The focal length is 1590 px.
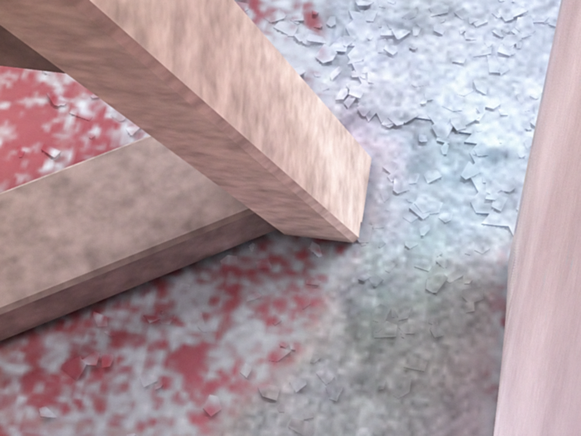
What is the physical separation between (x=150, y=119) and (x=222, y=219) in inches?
10.15

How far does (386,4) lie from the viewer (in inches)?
45.42

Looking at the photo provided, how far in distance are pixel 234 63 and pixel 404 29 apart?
0.380 m

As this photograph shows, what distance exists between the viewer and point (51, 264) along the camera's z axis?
1.009 metres

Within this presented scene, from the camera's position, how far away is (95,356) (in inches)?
40.00

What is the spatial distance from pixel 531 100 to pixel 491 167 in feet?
0.205

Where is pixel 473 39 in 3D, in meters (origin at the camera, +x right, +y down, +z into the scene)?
(0.130, -0.127, 1.131)

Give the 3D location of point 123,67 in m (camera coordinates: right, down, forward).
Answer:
(-0.071, -0.064, 0.678)

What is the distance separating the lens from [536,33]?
1.132 m

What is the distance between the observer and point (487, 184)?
1072 millimetres

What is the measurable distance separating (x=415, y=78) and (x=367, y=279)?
162 mm

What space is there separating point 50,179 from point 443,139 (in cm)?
27.0

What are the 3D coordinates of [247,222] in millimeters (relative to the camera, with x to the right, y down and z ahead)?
(-28, 3, 1034)

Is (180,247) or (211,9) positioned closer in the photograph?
(211,9)

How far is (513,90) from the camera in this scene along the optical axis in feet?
3.645

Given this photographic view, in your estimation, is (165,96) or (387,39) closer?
(165,96)

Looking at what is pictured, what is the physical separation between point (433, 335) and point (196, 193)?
0.179 meters

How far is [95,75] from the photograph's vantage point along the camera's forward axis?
69.9 centimetres

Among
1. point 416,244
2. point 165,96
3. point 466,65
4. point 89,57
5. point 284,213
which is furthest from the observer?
point 466,65

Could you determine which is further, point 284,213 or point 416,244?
point 416,244

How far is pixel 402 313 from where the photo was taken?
102.9 cm

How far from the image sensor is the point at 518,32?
3.712 ft

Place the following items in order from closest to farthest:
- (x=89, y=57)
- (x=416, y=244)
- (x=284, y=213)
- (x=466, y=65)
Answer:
(x=89, y=57) → (x=284, y=213) → (x=416, y=244) → (x=466, y=65)
